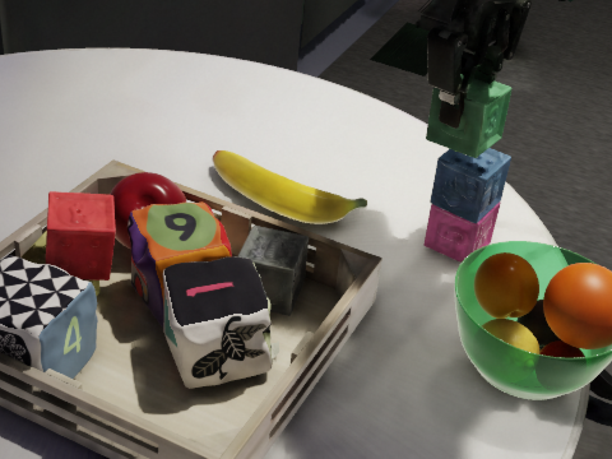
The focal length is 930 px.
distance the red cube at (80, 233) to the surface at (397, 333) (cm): 30
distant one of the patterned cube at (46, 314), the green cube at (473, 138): green cube
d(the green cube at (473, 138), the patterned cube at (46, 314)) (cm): 40
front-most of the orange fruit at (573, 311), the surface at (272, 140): orange fruit at (573, 311)
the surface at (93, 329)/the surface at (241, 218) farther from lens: surface at (241, 218)
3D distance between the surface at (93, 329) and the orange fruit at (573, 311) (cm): 39
